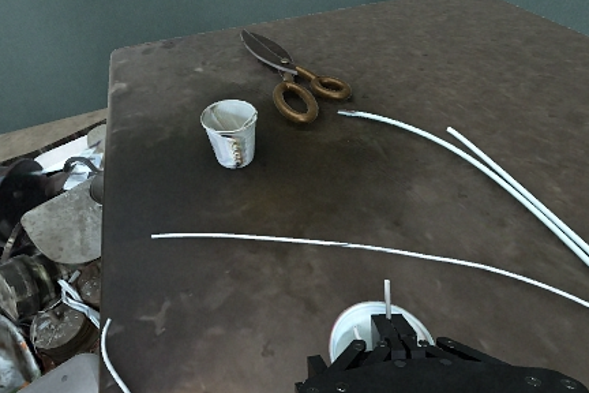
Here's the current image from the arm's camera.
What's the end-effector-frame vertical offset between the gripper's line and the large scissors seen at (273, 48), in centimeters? 24.0 up
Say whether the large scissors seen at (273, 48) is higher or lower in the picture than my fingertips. higher
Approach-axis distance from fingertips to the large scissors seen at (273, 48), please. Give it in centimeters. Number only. 36.1
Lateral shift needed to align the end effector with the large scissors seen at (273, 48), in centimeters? 6.8 left
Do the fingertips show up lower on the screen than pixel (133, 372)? no
